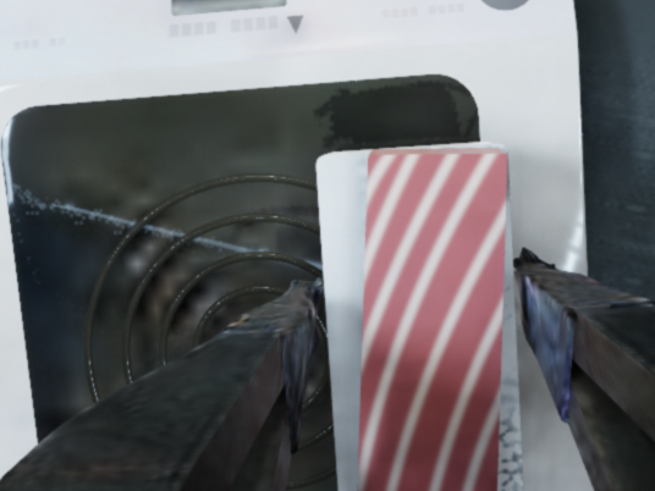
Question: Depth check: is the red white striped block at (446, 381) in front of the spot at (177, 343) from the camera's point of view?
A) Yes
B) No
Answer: A

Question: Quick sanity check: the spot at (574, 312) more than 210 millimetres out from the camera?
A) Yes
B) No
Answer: B

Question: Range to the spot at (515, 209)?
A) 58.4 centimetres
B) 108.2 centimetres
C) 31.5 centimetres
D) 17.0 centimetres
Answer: D

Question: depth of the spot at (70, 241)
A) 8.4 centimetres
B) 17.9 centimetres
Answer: B

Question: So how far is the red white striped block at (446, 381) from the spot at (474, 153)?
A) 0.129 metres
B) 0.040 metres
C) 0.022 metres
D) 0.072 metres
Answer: B

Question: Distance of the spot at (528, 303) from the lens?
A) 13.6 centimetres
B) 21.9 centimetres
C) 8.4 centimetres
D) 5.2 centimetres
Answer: A

